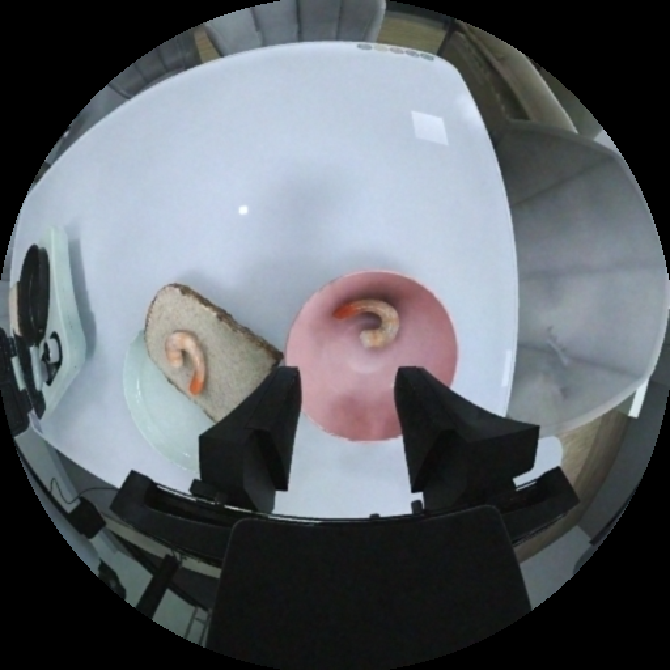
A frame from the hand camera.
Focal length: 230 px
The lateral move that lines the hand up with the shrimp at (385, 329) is 0.034 m to the right.
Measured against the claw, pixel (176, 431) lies left.
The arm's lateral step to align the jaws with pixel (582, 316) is 0.384 m to the right.
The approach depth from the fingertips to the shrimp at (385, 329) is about 0.079 m.
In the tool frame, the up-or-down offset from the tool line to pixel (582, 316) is 0.010 m up.
